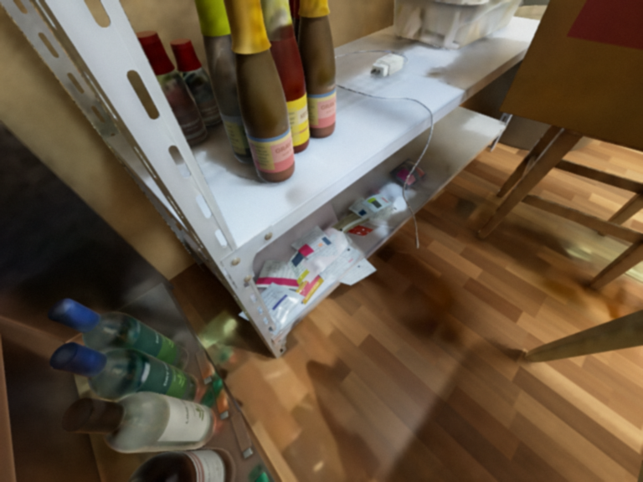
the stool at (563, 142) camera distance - 22.6 inches
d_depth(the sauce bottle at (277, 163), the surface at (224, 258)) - 2.1 inches
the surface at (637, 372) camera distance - 24.2 inches
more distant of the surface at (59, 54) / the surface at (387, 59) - the surface at (387, 59)
